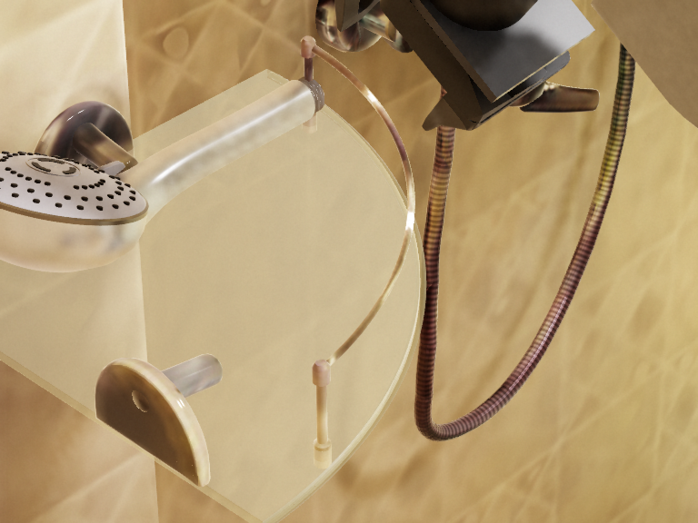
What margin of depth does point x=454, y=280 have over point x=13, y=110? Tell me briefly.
The camera's distance to point x=454, y=280 is greater than its distance to point x=13, y=110 by 0.66 metres.
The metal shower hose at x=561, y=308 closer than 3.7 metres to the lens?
Yes
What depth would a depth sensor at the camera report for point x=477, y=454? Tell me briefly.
From where the picture was taken, point x=477, y=454 is about 1.98 metres away.
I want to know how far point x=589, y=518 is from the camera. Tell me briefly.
The depth of point x=589, y=518 is 2.18 metres.
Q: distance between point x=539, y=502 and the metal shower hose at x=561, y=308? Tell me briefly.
The 3D distance between point x=539, y=502 and the metal shower hose at x=561, y=308 comes to 0.27 metres.
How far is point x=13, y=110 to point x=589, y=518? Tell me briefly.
Point x=13, y=110 and point x=589, y=518 are 1.11 metres apart.
